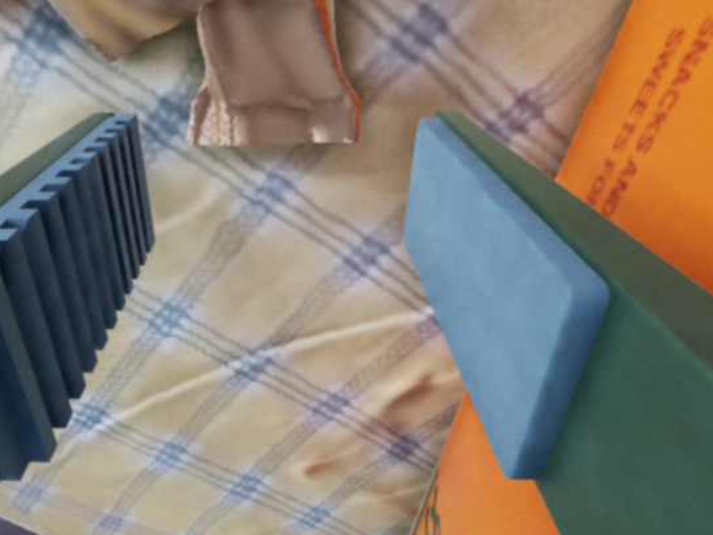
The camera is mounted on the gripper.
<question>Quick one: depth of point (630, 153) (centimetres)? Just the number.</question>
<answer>9.3</answer>
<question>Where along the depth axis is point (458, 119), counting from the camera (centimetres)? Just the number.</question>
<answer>7.3</answer>
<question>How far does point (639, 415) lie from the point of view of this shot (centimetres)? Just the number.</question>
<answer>3.8</answer>
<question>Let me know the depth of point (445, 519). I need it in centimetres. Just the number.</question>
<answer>15.2</answer>
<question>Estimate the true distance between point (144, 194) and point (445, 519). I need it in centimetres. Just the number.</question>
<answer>12.7</answer>
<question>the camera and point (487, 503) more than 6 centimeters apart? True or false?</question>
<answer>True.</answer>
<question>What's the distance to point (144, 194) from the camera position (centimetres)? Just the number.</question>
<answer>7.4</answer>
